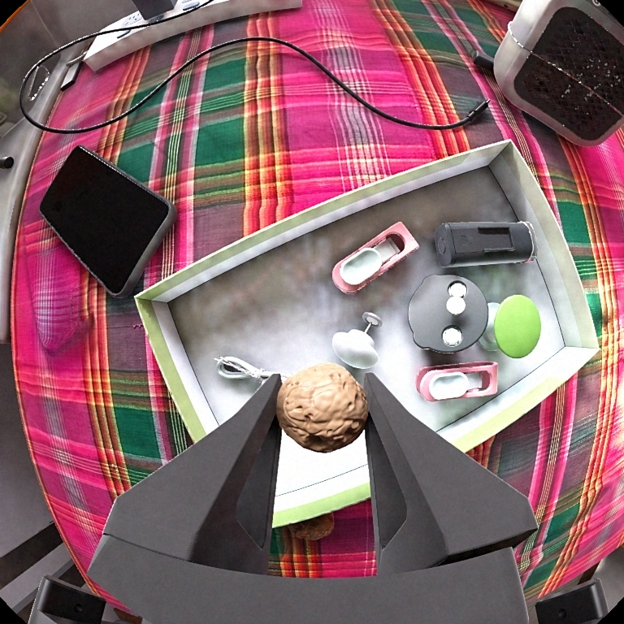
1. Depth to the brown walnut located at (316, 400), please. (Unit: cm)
about 8.7 cm
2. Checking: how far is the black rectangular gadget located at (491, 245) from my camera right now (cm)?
about 14.4 cm
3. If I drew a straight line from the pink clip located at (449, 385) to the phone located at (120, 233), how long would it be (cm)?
about 23.6 cm
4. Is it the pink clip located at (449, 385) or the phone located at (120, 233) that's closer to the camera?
the pink clip
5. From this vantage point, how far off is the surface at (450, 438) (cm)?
about 14.6 cm
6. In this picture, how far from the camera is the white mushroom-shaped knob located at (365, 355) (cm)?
about 14.2 cm
